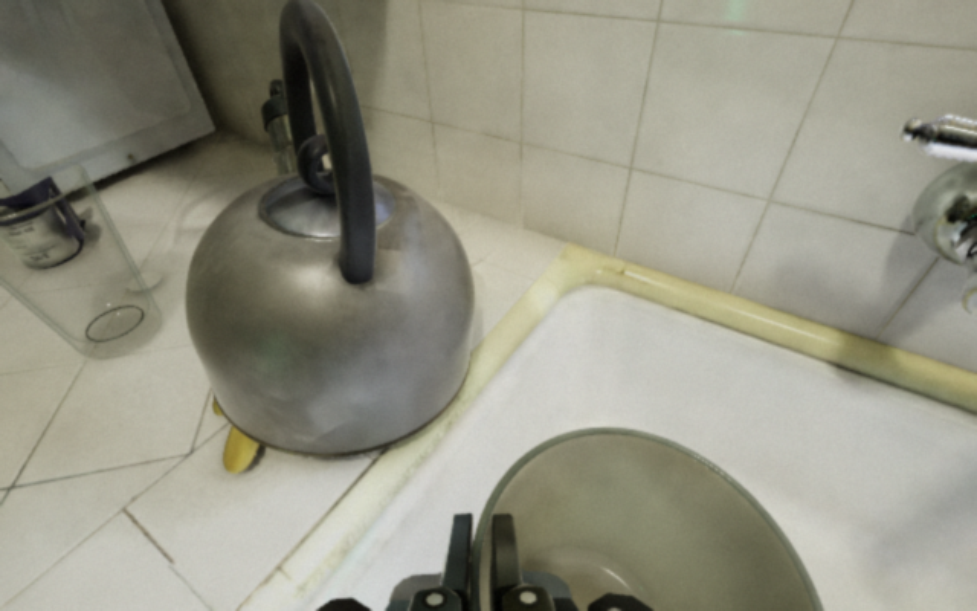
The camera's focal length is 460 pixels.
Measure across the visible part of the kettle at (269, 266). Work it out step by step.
Real size ≈ 15.0 cm
Edges: (186, 316), (406, 185)
Apparent size = √((406 − 186)² + (316 − 185)²) = 256 px
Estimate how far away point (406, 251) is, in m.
0.262
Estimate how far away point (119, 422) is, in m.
0.332
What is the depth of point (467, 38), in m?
0.411
